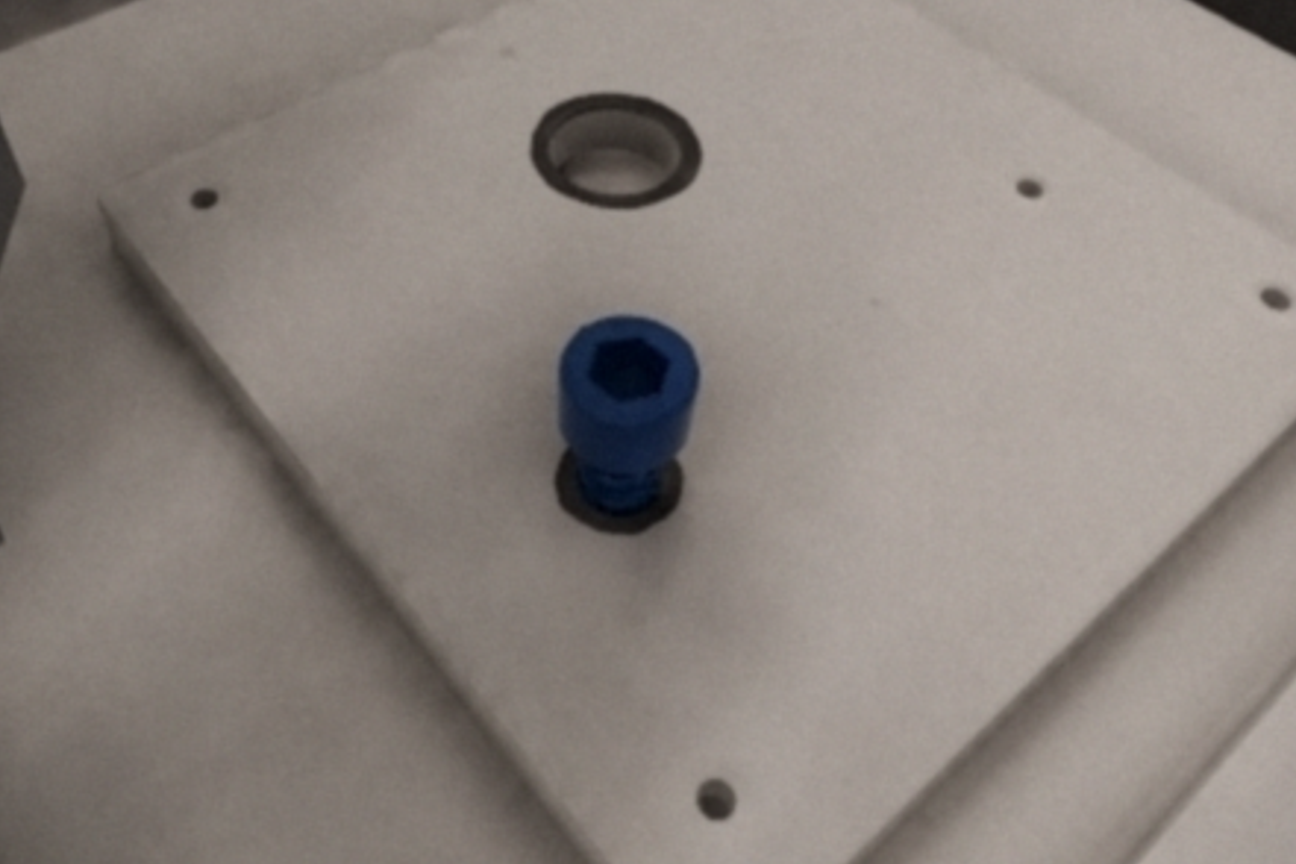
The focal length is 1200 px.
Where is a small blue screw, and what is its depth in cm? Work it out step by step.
Position in the image: (621, 433)
Edge pixels: (559, 415), (693, 415)
Span in pixels = 693 - 559 = 134 px
Actual span: about 1.2 cm
Depth = focal length * actual span / span in pixels = 1200 * 1.2 / 134 = 10.7 cm
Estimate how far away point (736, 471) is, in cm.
12.3
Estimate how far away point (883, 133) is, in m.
0.16
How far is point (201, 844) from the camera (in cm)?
10.6
